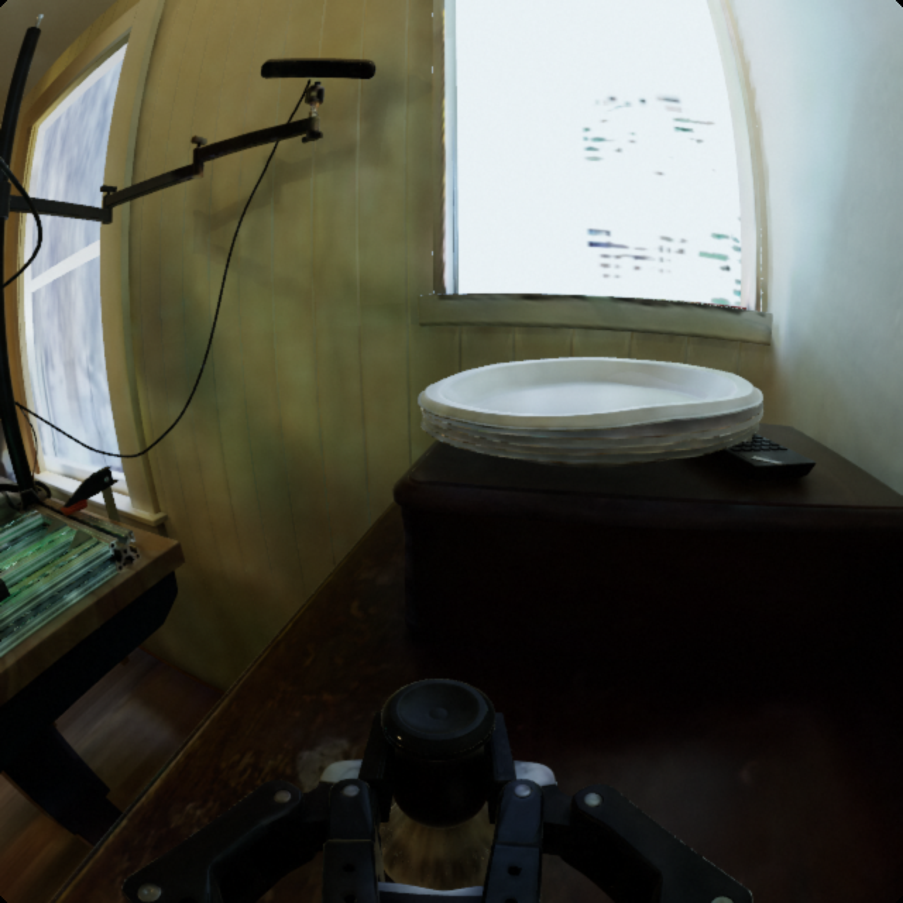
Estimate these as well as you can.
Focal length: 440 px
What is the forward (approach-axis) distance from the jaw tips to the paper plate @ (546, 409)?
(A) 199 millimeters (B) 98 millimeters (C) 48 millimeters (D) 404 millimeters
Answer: (A)
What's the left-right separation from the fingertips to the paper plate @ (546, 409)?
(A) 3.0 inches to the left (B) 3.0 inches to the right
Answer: (B)
